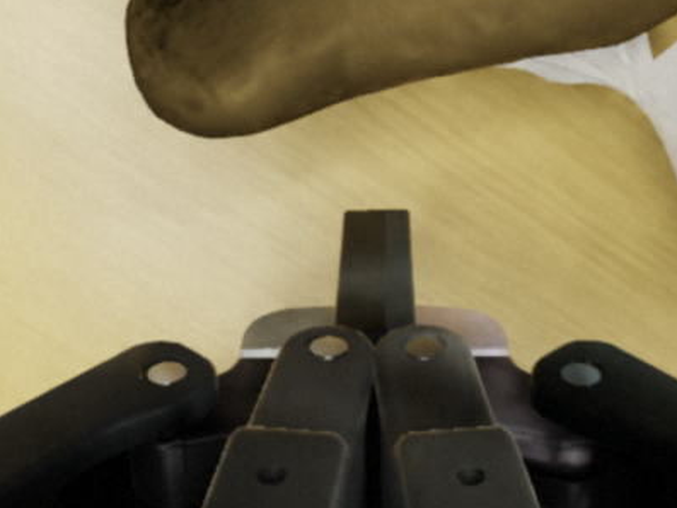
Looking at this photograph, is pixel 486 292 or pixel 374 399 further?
pixel 486 292

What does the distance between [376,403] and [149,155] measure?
4.65 inches

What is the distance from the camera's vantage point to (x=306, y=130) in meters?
0.240

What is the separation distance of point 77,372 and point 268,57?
123 millimetres

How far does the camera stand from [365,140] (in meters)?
0.241

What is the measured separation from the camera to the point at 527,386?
142 millimetres

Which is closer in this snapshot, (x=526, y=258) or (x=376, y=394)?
(x=376, y=394)

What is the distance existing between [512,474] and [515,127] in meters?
0.136

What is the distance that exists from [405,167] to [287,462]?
0.443ft

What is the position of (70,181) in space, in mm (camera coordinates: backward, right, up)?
(-247, -56, 15)

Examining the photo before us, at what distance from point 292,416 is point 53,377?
0.493ft

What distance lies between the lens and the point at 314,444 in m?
0.118

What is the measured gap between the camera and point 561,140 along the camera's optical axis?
0.786 feet

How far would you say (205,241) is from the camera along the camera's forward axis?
251mm

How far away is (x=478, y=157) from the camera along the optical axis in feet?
0.793

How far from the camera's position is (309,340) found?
0.469 feet

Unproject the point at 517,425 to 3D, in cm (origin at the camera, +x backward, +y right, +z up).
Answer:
(-13.5, 2.1, -2.0)

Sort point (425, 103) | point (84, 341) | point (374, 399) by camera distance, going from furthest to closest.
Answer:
point (84, 341) → point (425, 103) → point (374, 399)

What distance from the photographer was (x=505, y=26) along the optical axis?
0.535 feet

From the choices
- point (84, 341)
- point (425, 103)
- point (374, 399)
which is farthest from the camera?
point (84, 341)

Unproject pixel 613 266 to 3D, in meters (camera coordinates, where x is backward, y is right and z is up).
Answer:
(-0.251, 0.060, -0.003)

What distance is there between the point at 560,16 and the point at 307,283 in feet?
0.355
